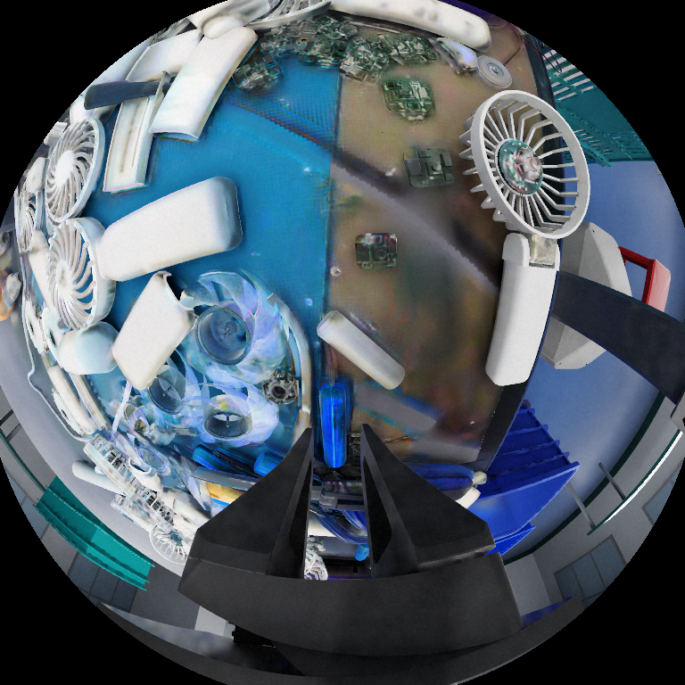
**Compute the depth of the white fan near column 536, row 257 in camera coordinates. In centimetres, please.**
7.0 cm

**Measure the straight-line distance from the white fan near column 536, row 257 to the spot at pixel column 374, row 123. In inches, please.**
3.1 in

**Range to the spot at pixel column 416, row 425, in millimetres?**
129 mm

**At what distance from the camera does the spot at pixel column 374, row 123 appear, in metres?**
0.069 m

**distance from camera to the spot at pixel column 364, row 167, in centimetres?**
7.7 cm

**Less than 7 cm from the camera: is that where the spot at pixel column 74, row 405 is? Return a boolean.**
false

